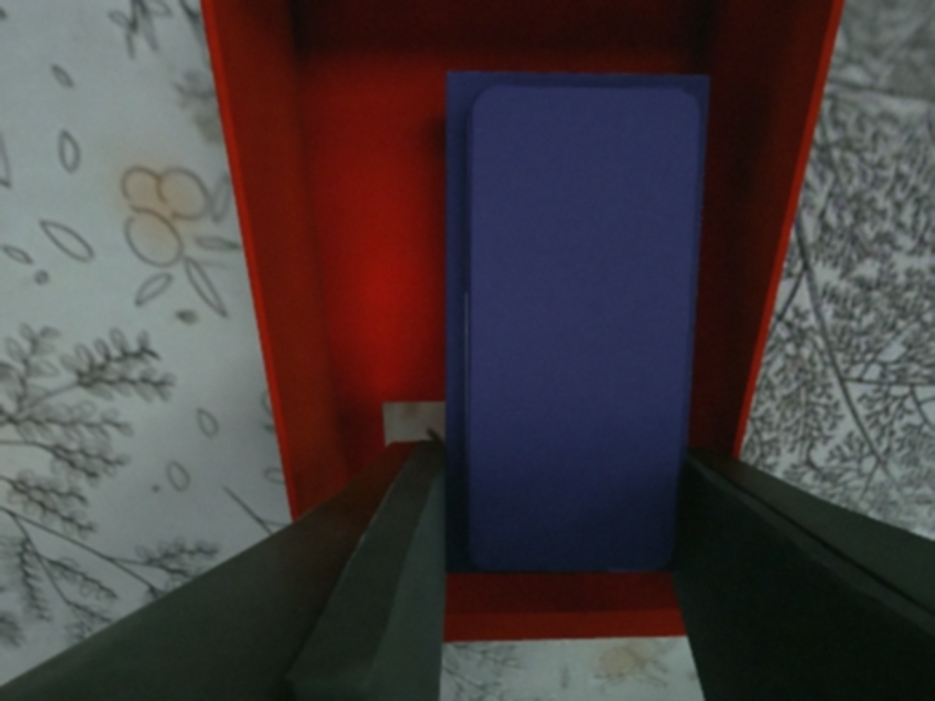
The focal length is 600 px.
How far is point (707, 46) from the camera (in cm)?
8.9
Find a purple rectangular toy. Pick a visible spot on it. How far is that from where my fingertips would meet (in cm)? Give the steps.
Where the fingertips would meet: at (553, 537), depth ≈ 9.0 cm
Purple rectangular toy: at (590, 477), depth ≈ 7.4 cm
Ahead = object depth − fingertip depth = 7.4 − 9.0 = -1.6 cm
Right of the fingertips ≈ 0.2 cm
Down from the fingertips ≈ -1.2 cm
Distance = √(ahead² + right² + down²) = √((-1.6)² + 0.2² + (-1.2)²) = 2.0 cm
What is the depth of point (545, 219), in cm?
7.0
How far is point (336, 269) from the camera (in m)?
0.103
